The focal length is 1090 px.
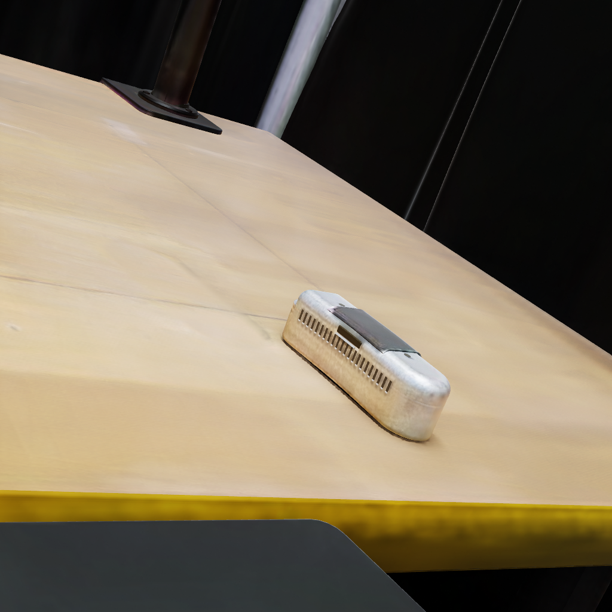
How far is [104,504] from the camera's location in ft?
0.92

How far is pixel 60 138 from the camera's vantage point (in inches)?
25.21

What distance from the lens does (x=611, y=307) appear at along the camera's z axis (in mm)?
733

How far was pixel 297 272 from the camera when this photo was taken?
566mm

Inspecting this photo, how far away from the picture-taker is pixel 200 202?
2.055 ft

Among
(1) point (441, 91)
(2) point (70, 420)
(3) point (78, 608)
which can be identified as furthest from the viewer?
(1) point (441, 91)

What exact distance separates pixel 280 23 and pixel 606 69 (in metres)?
0.38

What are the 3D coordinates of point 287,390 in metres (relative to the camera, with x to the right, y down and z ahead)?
(-0.007, 0.031, 0.401)

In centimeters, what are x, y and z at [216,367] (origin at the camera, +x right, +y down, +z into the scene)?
(-3.3, 2.2, 39.5)

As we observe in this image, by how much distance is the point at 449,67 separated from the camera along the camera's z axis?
90.4 centimetres

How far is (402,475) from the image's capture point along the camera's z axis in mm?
369

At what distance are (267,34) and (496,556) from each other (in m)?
0.74

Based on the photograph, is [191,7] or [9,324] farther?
[191,7]

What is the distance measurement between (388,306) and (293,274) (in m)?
0.05

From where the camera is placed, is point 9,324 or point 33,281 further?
point 33,281

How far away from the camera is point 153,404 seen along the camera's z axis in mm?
344

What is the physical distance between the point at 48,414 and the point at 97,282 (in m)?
0.13

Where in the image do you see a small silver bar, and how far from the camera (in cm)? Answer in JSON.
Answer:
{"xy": [343, 352], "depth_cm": 42.3}
